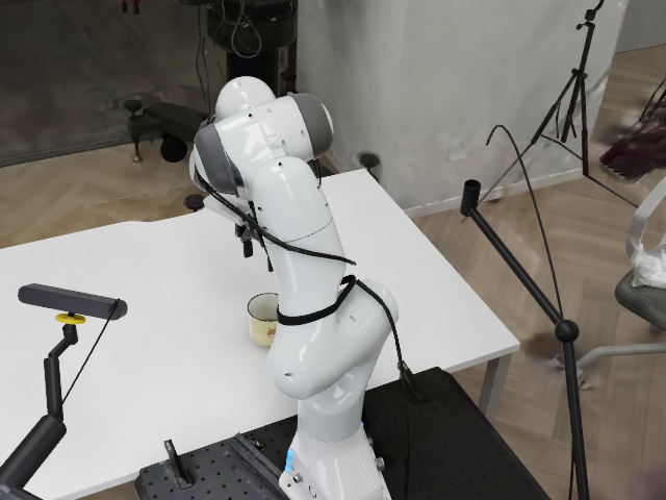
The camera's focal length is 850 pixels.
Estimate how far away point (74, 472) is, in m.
1.65
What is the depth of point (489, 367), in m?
2.09
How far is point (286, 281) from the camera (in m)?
1.27
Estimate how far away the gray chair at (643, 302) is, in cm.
270.0
